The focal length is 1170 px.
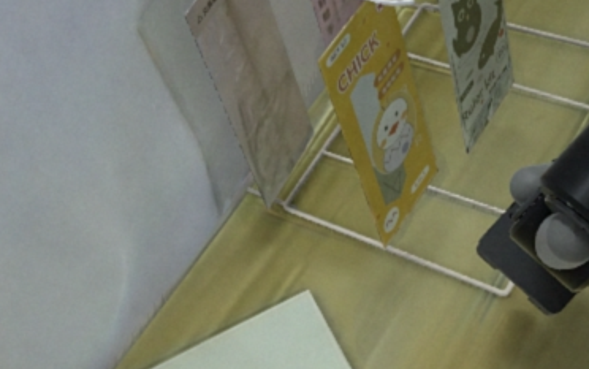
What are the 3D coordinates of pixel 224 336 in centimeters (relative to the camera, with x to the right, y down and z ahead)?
(-5.6, 11.9, 92.5)

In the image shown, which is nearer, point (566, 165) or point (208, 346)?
point (566, 165)

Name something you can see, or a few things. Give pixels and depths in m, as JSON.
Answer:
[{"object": "yellow chick package", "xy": [390, 116], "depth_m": 0.810}, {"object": "beige flat package", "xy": [274, 100], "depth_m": 0.901}, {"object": "white wire rack", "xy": [334, 133], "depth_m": 1.024}]

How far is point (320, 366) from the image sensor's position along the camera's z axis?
890 millimetres

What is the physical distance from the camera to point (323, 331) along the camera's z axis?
907 mm

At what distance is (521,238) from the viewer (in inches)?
25.66

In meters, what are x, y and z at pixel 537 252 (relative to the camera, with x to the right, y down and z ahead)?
(0.131, 0.037, 0.648)

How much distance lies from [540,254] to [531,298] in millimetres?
121

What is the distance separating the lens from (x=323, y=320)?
913mm

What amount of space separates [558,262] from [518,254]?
0.455ft

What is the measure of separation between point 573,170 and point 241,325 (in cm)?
40.2

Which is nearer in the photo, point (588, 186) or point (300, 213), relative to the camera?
point (588, 186)

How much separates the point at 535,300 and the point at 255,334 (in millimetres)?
253

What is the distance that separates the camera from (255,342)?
91.5 centimetres

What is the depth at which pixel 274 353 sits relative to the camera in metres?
0.905

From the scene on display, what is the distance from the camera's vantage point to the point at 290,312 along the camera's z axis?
3.032 feet

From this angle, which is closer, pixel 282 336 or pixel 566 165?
pixel 566 165

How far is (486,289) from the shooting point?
89.9 cm
